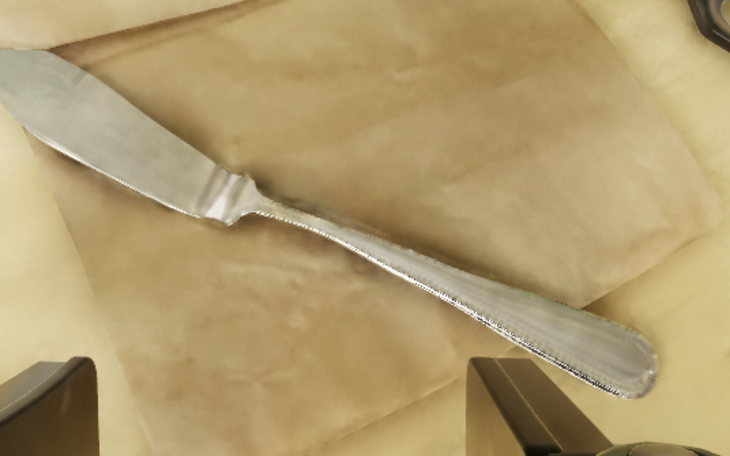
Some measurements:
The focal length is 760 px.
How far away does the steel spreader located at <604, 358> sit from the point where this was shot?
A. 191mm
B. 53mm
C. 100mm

A. 191mm

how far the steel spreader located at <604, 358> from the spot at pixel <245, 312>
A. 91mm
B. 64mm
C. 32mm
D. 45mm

A. 91mm

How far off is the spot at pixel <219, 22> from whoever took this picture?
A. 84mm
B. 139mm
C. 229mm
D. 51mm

C. 229mm

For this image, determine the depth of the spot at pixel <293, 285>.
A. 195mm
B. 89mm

A. 195mm

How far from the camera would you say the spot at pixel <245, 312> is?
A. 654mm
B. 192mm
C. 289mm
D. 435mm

B. 192mm

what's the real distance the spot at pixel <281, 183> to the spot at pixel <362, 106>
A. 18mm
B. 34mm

B. 34mm

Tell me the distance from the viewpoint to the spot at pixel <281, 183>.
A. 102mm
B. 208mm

B. 208mm

